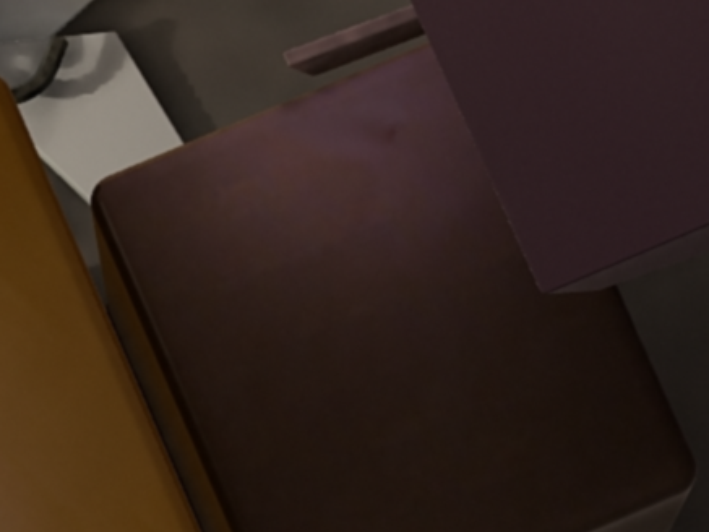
Identify the one closer to the camera: the spot at pixel (490, 300) or the spot at pixel (85, 174).
Answer: The spot at pixel (490, 300)
From the camera, how far is the dark brown box @ (276, 383)? Use meters.
Answer: Roughly 1.88 m
At what distance from the camera does the spot at pixel (135, 519) appear? Use meters.
Answer: Roughly 1.79 m
